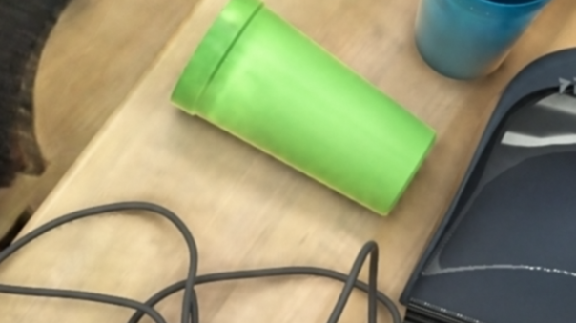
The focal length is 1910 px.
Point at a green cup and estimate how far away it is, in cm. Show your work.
Pixel: (354, 131)
Opposite edges: (201, 41), (413, 176)
Apparent span = √((413 − 201)² + (176 − 41)²) = 251 px
True span ≈ 15.3 cm
Depth = focal length × true span ÷ apparent span = 1910 × 15.3 ÷ 251 = 116.4 cm
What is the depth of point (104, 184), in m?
1.209
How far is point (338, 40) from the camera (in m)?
1.259
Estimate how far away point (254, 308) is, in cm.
118.1
